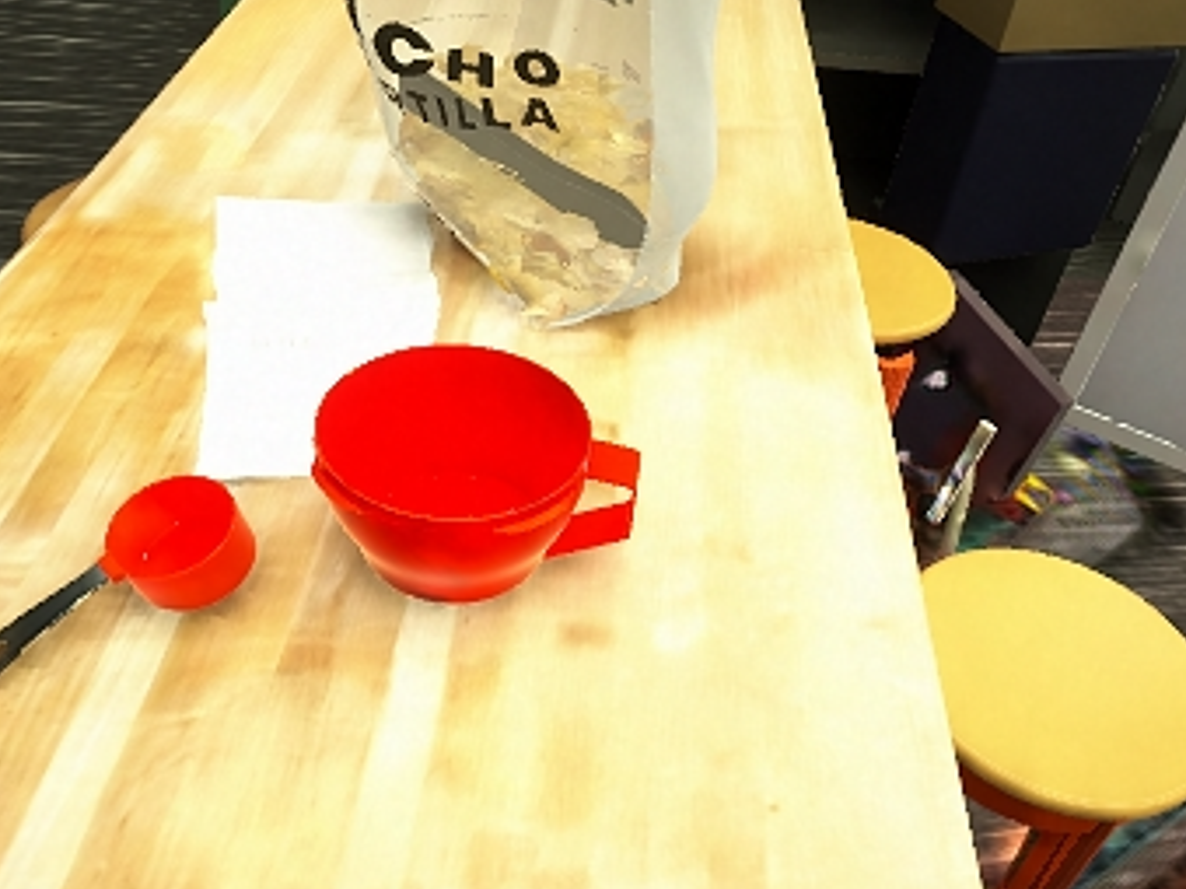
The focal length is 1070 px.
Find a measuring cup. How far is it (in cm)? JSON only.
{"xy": [194, 537], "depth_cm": 54.8}
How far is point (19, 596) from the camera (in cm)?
51.9
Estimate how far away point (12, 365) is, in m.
0.64
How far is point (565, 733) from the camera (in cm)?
51.1
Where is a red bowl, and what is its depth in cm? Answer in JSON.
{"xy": [495, 460], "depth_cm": 61.6}
